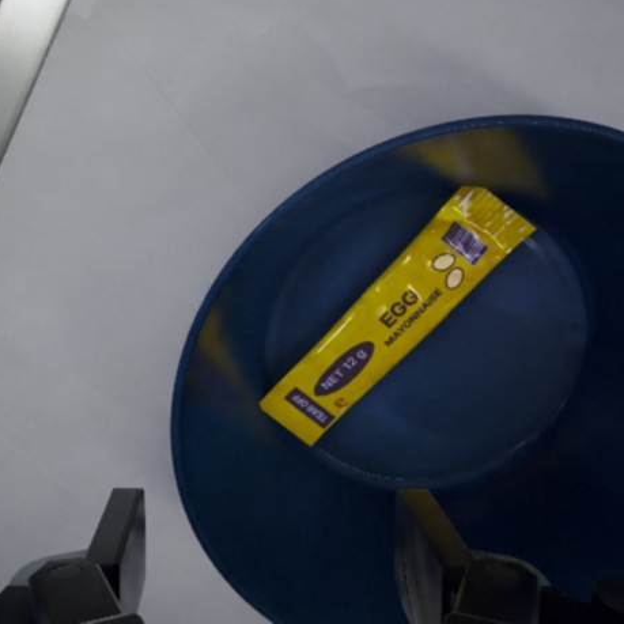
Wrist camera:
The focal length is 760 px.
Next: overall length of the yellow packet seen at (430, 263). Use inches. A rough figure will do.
4 in.

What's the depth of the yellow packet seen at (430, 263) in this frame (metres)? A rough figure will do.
Roughly 0.26 m from the viewpoint.

